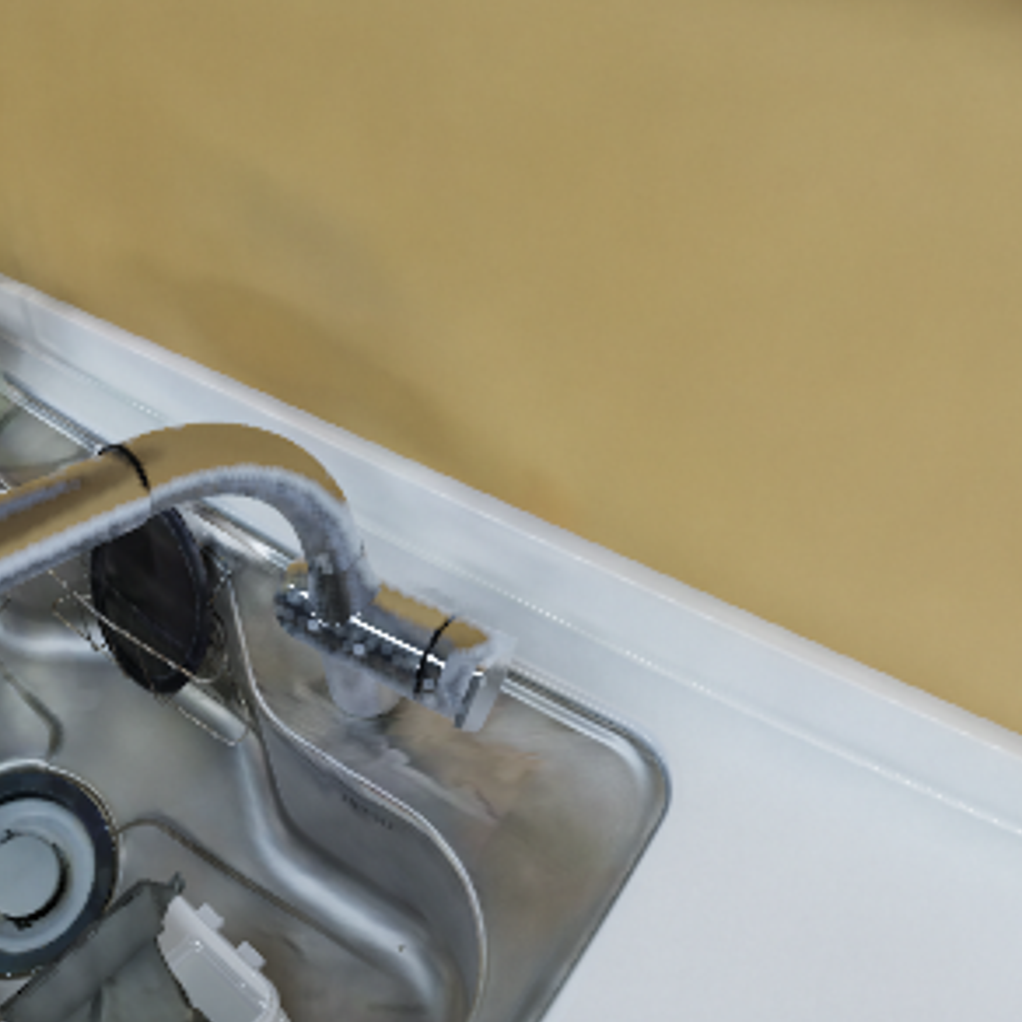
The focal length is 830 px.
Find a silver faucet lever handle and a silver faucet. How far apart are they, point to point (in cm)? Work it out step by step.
Silver faucet lever handle: at (463, 656), depth: about 38.3 cm
Silver faucet: at (365, 663), depth: about 40.9 cm
Offset across the image: about 5.3 cm
Depth offset = 40.9 - 38.3 = 2.6 cm
Distance = sqrt(offset across the image^2 + depth offset^2) = sqrt(5.3^2 + 2.6^2) = 5.9 cm
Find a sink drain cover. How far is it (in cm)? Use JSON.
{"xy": [26, 876], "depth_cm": 55.0}
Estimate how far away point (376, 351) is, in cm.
49.3
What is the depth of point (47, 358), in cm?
70.8
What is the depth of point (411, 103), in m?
0.377
